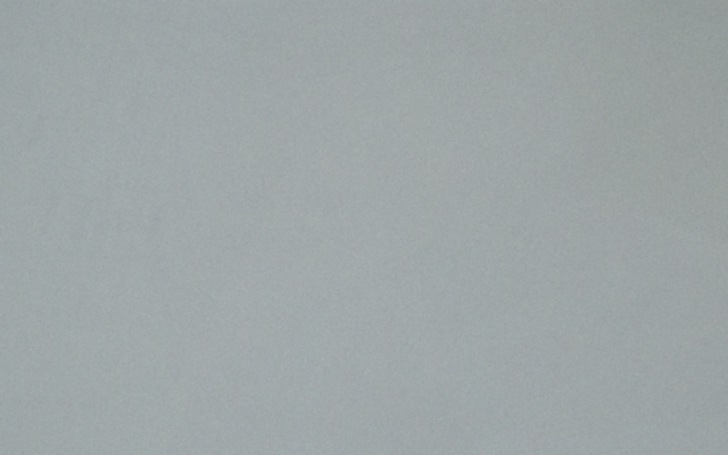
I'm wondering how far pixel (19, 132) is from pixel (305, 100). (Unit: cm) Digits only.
8.6
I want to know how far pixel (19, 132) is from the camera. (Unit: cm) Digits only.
67.4
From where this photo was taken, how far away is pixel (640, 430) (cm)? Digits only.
60.0
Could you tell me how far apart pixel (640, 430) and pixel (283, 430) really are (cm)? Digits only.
9.6
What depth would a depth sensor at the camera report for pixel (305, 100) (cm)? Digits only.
66.9
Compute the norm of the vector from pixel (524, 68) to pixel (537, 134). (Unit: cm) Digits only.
2.4
